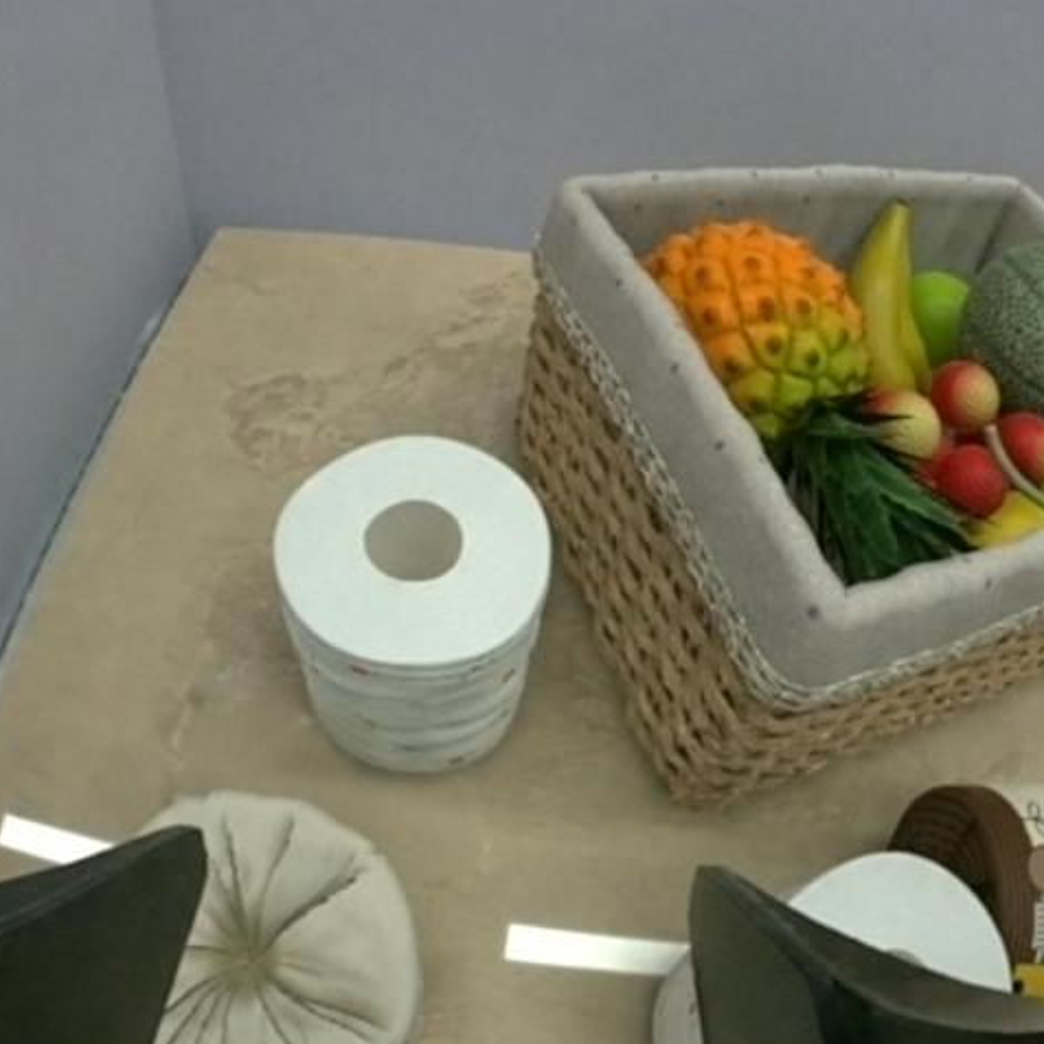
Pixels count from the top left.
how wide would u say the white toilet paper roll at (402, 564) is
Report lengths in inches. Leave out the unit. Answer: 3.8
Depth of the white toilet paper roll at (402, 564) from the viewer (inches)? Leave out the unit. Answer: 14.8
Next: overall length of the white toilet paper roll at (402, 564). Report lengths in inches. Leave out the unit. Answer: 6.0
